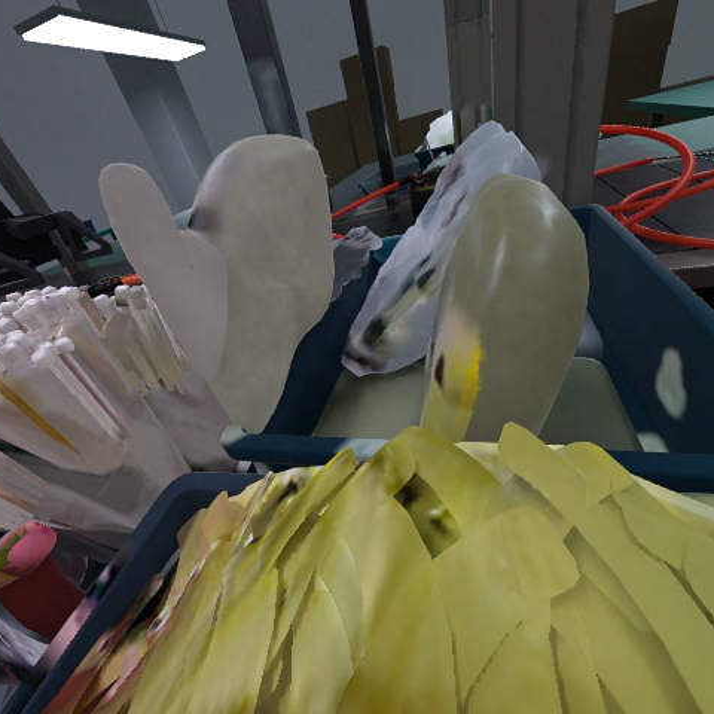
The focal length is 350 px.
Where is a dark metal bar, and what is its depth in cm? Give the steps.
Position in the image: (258, 20)
Edges: (248, 74), (283, 64)
Span in the image = sqrt((283 - 248)^2 + (74 - 64)^2) = 36 px
Physical span ≈ 3.7 cm
Depth = focal length * physical span / span in the image = 350 * 3.7 / 36 = 36.0 cm
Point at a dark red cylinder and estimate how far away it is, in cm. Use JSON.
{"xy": [37, 595], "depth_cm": 11.2}
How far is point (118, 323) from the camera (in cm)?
15.0
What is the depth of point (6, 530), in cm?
17.1
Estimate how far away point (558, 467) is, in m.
0.069
